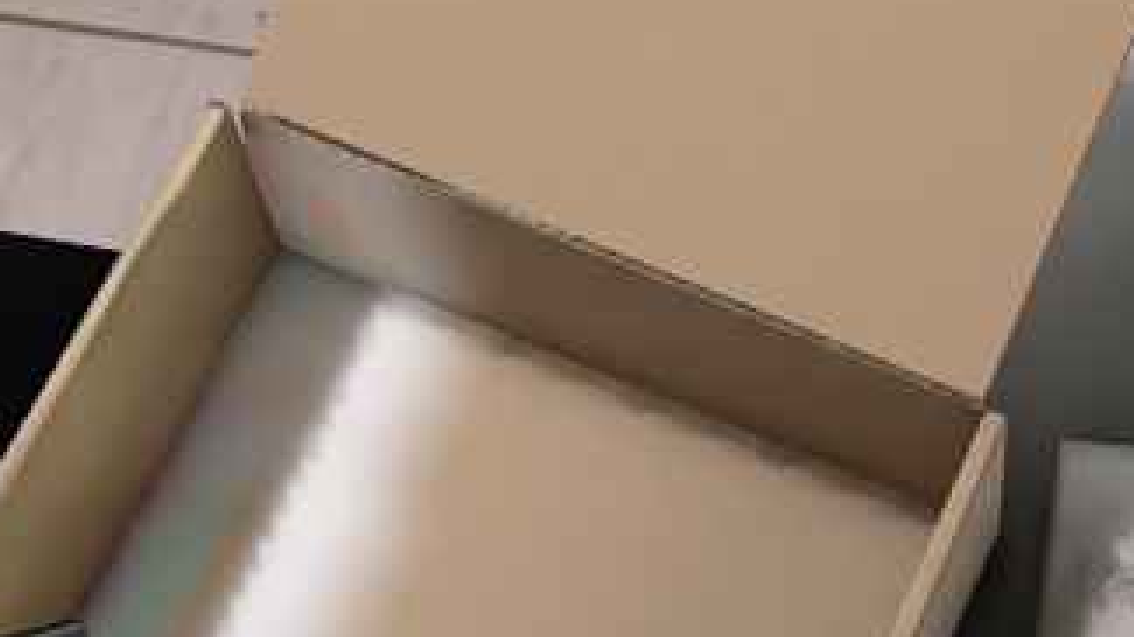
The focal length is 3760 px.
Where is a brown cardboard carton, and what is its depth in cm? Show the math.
Position in the image: (323, 369)
Edge pixels: (219, 101), (1004, 456)
Span in the image = √((1004 - 219)² + (456 - 101)²) = 862 px
Physical span ≈ 26.1 cm
Depth = focal length × physical span / span in the image = 3760 × 26.1 / 862 = 113.8 cm
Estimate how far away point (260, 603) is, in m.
1.15
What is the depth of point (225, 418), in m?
1.18
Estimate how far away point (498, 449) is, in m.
1.17
